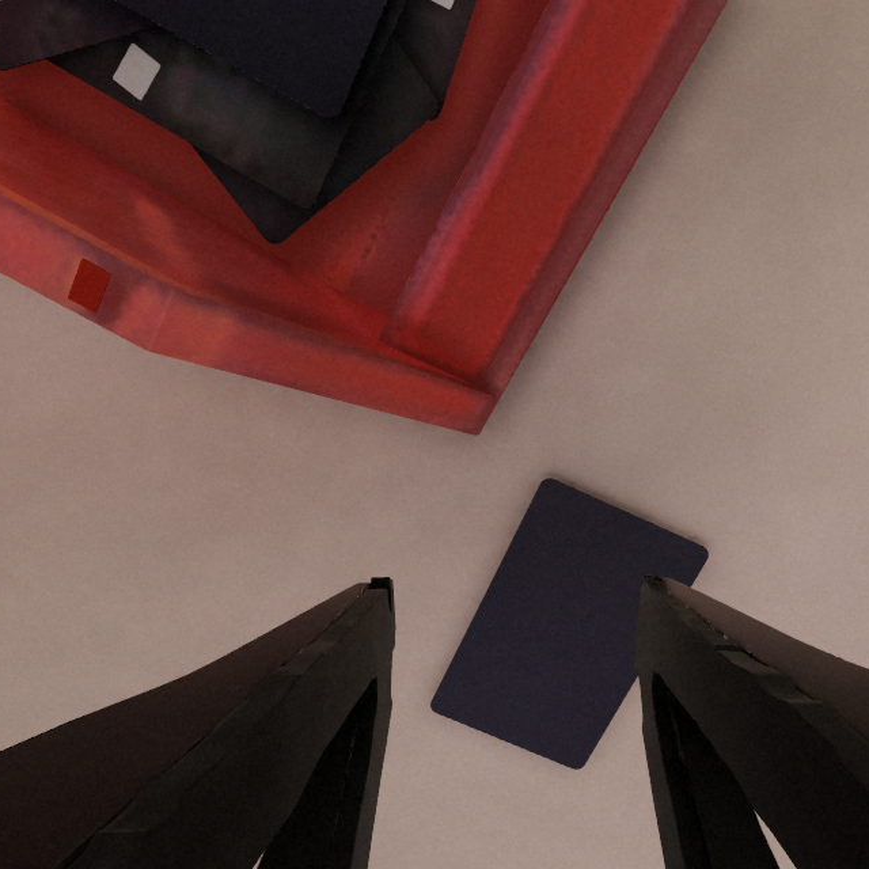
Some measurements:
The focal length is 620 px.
> In the wrist camera image, what side-to-side and up-down translation aligns the tool tip with point (435, 694)? Report lengths in centimeters.
2.4 to the left, then 9.0 down
> From this vantage point, how far off is the dark navy card seen at (551, 598)? Report lengths in centimeters. Just the number.
18.4
> The dark navy card seen at (551, 598) sideways from the fingers: how far? Report lengths in centimeters.
1.2 to the right
> Compute the distance along the gripper's forward axis from the finger tips to point (435, 694). Report lengths in centimeters. Just the number.
7.7
> sideways + vertical offset from gripper axis to point (56, 668)
Report lengths in centimeters.
14.6 to the left, then 8.5 down
> Still short of point (56, 668) after the jaws advance 20 centimeters straight ahead?
No
